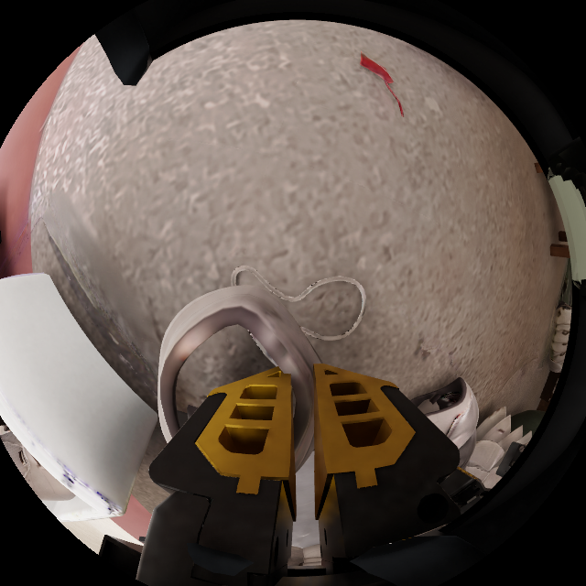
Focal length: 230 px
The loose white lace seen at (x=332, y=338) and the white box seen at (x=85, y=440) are 28.2 cm apart.
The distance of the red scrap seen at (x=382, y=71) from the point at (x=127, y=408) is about 55.6 cm.
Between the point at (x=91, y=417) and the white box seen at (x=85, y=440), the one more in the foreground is the white box seen at (x=85, y=440).
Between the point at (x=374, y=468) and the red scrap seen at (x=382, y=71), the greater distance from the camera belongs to the red scrap seen at (x=382, y=71).
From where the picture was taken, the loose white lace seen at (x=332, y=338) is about 24.9 cm away.
